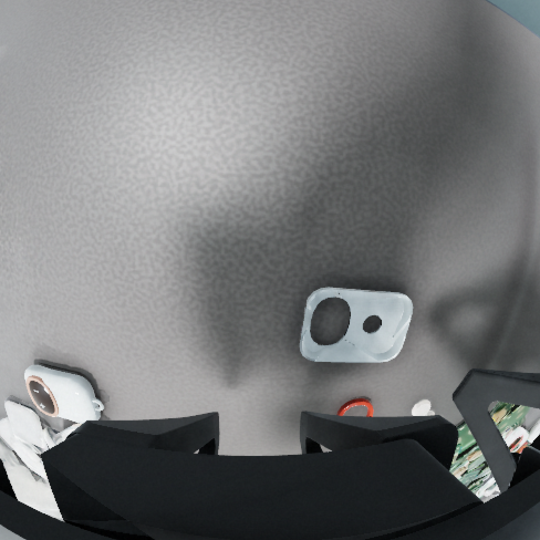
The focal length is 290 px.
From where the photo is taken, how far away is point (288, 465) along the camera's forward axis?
0.131ft

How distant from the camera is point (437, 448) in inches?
1.79

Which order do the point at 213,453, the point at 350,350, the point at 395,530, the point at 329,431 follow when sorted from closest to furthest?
1. the point at 395,530
2. the point at 329,431
3. the point at 213,453
4. the point at 350,350

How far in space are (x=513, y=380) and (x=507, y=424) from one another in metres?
0.172

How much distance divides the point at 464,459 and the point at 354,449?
23.2 cm

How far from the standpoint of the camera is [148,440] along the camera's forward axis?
43 mm

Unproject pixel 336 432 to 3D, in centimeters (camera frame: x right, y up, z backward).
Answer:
(1.9, -4.4, -6.9)

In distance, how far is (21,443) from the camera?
13.9 cm

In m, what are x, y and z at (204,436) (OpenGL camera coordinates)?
(-0.021, -0.055, -0.081)

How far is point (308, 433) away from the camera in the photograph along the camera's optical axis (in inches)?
3.83

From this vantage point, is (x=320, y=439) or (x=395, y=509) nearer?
(x=395, y=509)

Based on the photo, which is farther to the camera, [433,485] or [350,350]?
[350,350]

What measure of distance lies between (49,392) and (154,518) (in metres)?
0.153

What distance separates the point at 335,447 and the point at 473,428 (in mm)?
63

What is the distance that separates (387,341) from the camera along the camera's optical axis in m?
0.134

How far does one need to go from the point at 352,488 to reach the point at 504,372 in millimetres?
94

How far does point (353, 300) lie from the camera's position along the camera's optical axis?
0.414 ft

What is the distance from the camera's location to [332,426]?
0.072 m

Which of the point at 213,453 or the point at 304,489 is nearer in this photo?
the point at 304,489

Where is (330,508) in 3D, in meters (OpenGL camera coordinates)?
(0.009, -0.033, -0.030)

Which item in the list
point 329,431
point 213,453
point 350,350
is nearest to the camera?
point 329,431

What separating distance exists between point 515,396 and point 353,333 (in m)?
0.081

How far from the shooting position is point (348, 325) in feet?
0.431
